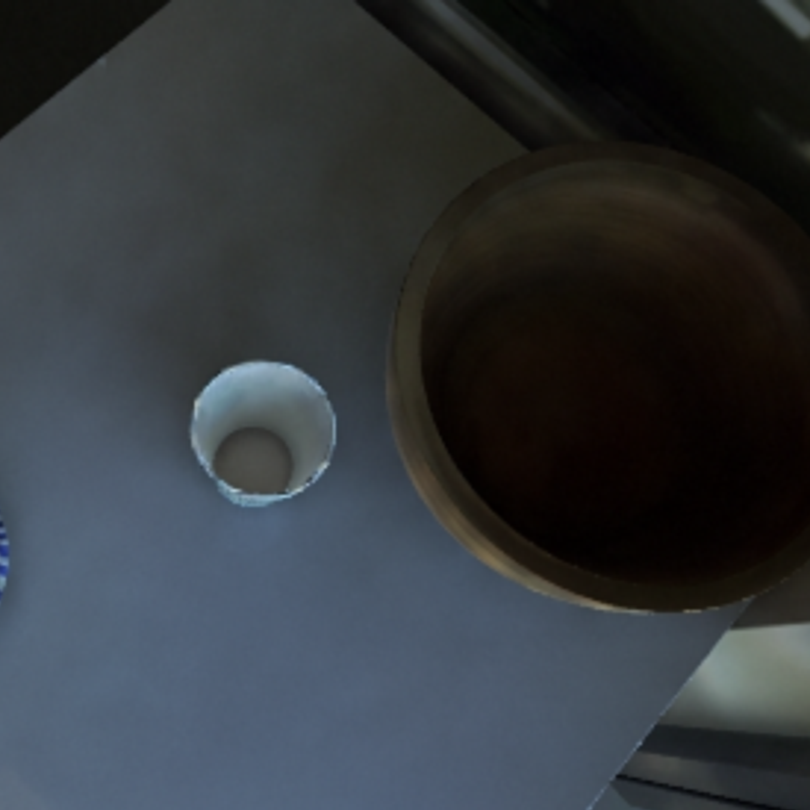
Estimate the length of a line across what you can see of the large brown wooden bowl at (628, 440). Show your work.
Physical size ≈ 30.2 cm
Edges: (630, 141), (630, 611)
Size in pixels = 611 − 141 = 470 px
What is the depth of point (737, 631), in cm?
70.8
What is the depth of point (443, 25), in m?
0.828
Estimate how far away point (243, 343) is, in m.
0.725
